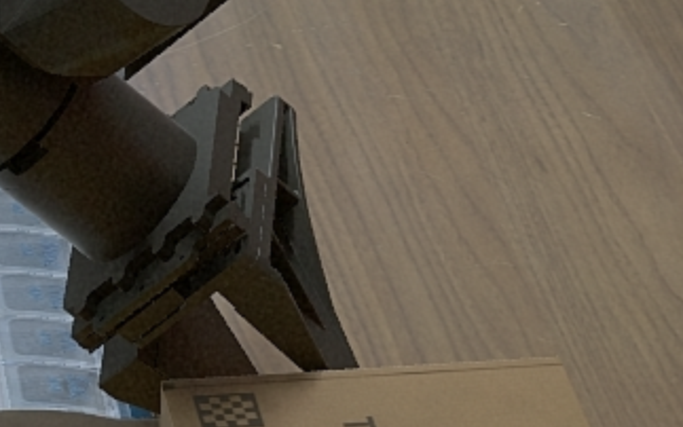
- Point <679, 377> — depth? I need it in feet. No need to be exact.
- 5 feet
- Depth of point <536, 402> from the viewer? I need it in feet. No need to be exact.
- 5 feet
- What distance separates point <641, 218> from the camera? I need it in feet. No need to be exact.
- 6 feet
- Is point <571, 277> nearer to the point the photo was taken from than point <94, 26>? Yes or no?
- No
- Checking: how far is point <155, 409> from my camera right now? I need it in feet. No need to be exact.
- 5 feet
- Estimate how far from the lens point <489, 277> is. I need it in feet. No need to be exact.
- 5 feet
